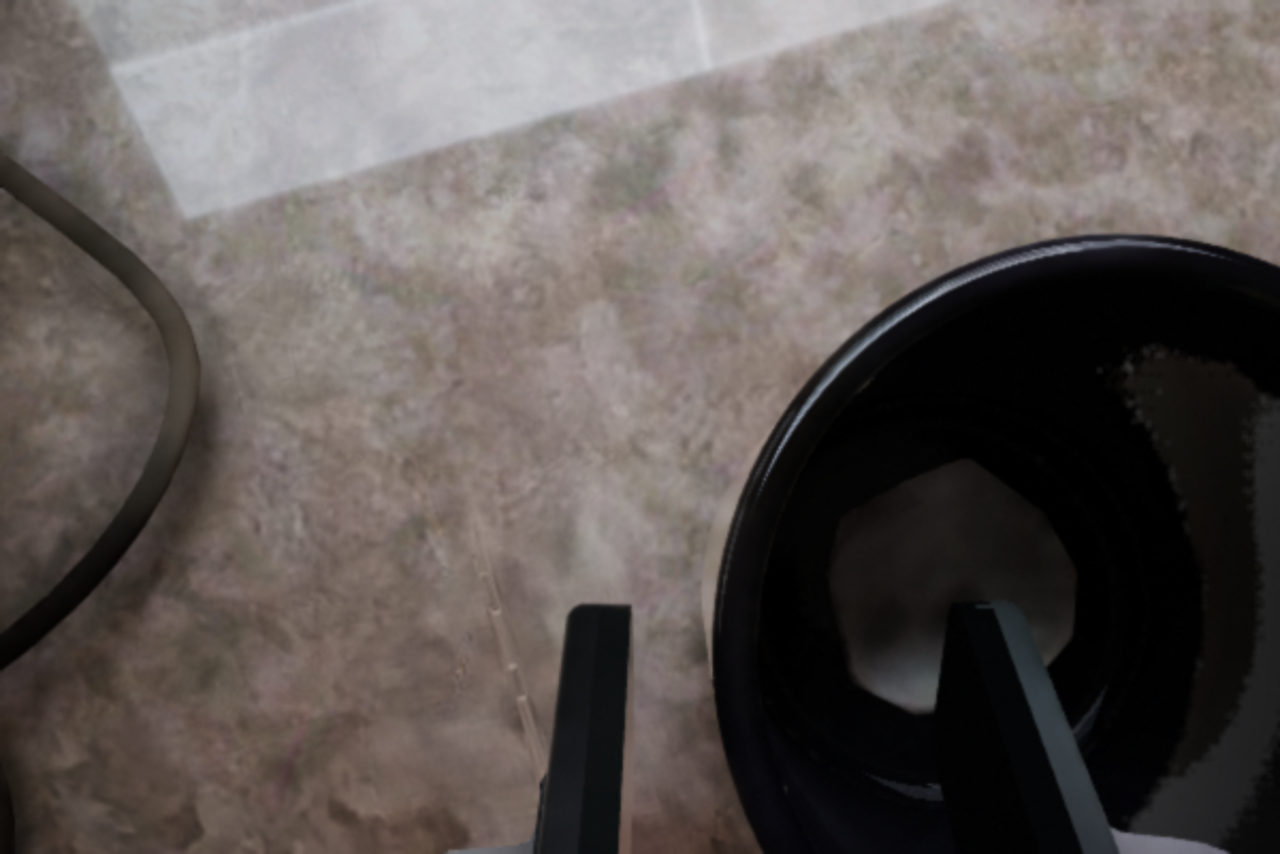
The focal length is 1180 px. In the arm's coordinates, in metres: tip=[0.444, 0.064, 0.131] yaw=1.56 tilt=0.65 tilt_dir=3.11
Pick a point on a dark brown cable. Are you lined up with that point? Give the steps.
Dark brown cable: at (139, 282)
Going straight down, the gripper lands at: (741, 613)
Gap right in the picture ≈ -0.103 m
Gap up in the picture ≈ 0.056 m
Picture right, in the arm's axes = (cos(yaw), sin(yaw)) = (cos(1.56), sin(1.56)) = (0.011, 1.000)
Picture up, in the arm's axes = (-sin(yaw), cos(yaw)) = (-1.000, 0.011)
Move = gap right * picture right + gap up * picture up = -0.103 * (0.011, 1.000) + 0.056 * (-1.000, 0.011) = (-0.057, -0.102) m
Target = tip + move = (0.444, 0.064) + (-0.057, -0.102) = (0.387, -0.038) m
Distance to move = sqrt((-0.057)^2 + (-0.102)^2) = 0.117 m
Lined up (within 0.02 m)? 0.117 >= 0.02, so no
